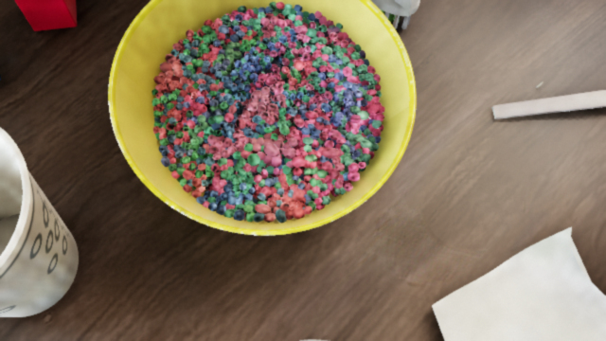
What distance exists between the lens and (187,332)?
1.150 feet

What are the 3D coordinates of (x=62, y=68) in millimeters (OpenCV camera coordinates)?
(-165, -70, 406)

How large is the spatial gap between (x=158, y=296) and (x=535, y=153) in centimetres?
26.5

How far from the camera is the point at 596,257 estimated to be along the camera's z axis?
38.1 centimetres

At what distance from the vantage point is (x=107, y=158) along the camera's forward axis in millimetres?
385

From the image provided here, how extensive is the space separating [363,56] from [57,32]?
21.5cm

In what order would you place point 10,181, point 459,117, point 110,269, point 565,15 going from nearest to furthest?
point 10,181
point 110,269
point 459,117
point 565,15

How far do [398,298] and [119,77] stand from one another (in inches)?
8.32

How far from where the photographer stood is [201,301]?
1.171 feet

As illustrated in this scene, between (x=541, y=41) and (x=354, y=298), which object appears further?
(x=541, y=41)

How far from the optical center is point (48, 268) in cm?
30.2

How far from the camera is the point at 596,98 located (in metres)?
0.411

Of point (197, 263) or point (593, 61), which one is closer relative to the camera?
point (197, 263)

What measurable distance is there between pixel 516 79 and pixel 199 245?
0.822ft

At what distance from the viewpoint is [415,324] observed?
1.180ft

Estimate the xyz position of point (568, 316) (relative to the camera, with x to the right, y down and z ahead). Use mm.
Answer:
(163, 90, 365)

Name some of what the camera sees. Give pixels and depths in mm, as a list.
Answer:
- small multicoloured pellets (322, 58): 375 mm
- yellow bowl (171, 18): 367 mm

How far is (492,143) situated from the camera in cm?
40.5
